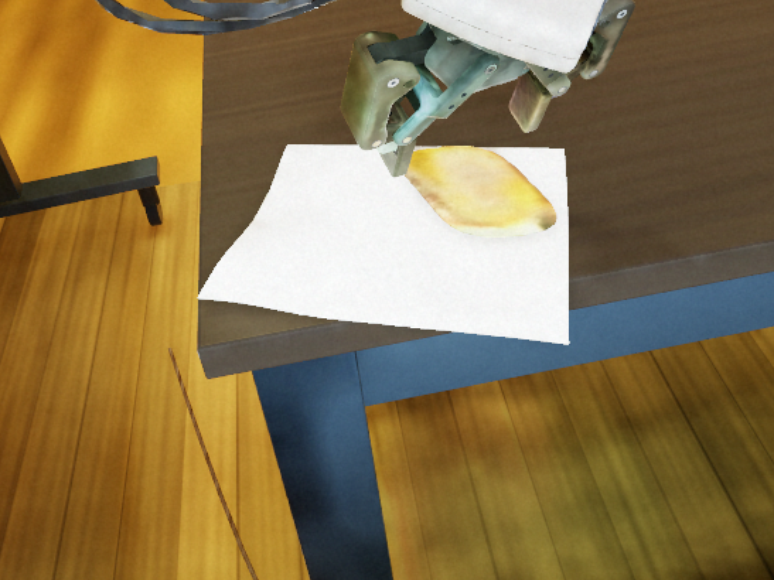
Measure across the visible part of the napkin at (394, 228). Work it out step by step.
Actual size ≈ 18.3 cm
Edges: (257, 213), (568, 247)
Apparent size = √((568 − 257)² + (247 − 213)²) = 313 px
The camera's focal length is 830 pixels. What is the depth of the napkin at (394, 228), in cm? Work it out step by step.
Depth = focal length × actual size / apparent size = 830 × 18.3 / 313 = 48.5 cm
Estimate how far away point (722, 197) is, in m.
0.480
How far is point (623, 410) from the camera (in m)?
1.251
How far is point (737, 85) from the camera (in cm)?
57.4
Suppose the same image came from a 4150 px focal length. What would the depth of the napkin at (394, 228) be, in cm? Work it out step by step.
Depth = focal length × actual size / apparent size = 4150 × 18.3 / 313 = 242.6 cm
